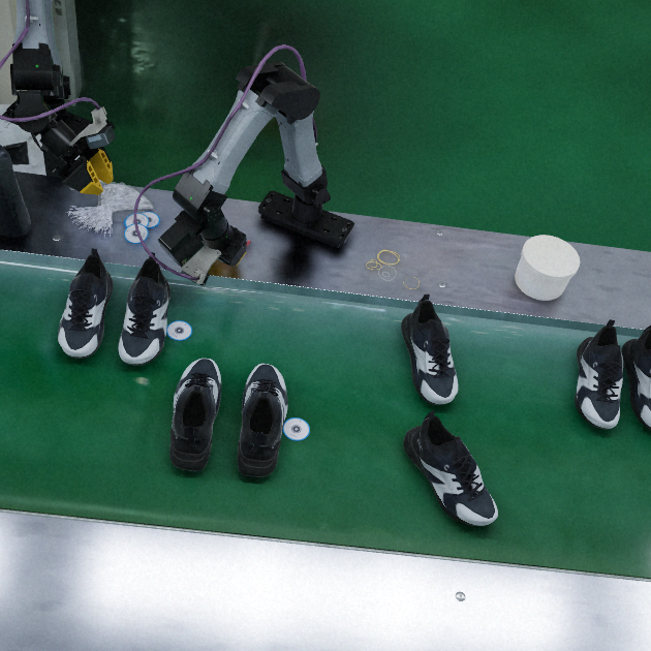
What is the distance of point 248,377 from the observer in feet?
5.50

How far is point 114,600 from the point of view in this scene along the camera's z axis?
1383 millimetres

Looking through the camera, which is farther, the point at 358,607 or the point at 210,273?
the point at 210,273

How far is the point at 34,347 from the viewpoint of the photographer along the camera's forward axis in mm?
1697

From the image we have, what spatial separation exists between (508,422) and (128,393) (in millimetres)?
709

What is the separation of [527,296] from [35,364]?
3.253 ft

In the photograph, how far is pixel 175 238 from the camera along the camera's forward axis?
1.65 m

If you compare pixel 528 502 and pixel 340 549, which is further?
pixel 528 502

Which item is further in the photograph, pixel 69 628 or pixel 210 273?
pixel 210 273

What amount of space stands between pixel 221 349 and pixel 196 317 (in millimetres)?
92

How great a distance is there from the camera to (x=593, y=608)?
1.49 metres

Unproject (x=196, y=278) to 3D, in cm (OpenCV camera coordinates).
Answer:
(-24.4, -8.9, 174.0)

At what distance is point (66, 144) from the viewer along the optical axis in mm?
1681

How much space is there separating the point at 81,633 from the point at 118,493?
0.26 m

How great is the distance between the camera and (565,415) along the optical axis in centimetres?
176.2

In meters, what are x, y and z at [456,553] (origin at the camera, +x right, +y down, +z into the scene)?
(0.220, 0.383, 1.542)

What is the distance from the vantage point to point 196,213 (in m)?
1.60

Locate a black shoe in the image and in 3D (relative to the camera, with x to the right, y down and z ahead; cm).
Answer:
[457,498], at (22.3, 29.4, 155.8)
